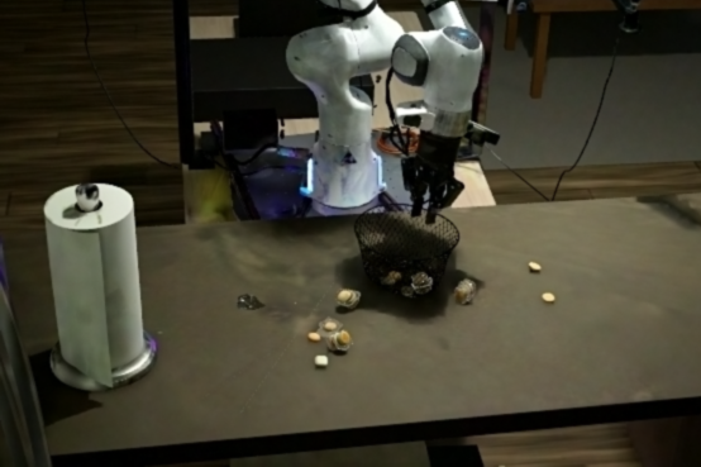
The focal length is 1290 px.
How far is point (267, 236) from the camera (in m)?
2.539
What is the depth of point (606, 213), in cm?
266.8
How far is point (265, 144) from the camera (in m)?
2.788
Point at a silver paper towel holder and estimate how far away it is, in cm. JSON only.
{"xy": [132, 370], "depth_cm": 214.4}
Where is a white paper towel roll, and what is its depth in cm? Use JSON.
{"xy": [82, 285], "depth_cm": 202.4}
